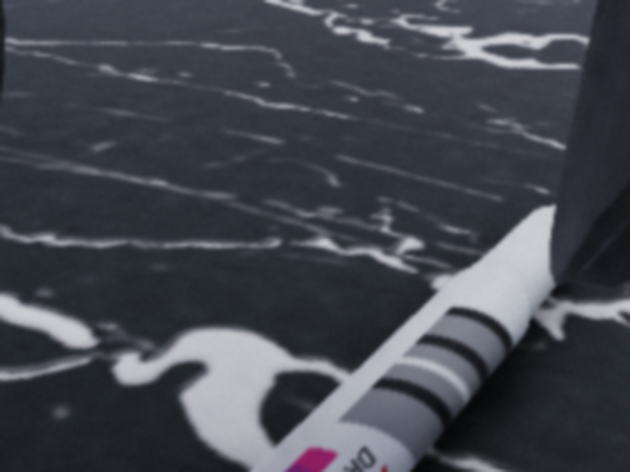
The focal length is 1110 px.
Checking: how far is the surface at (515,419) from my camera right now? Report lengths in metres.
It's about 0.112 metres away.
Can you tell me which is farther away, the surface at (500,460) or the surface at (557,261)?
The surface at (500,460) sits farther back.
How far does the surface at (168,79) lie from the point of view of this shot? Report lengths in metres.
Around 0.202 metres.
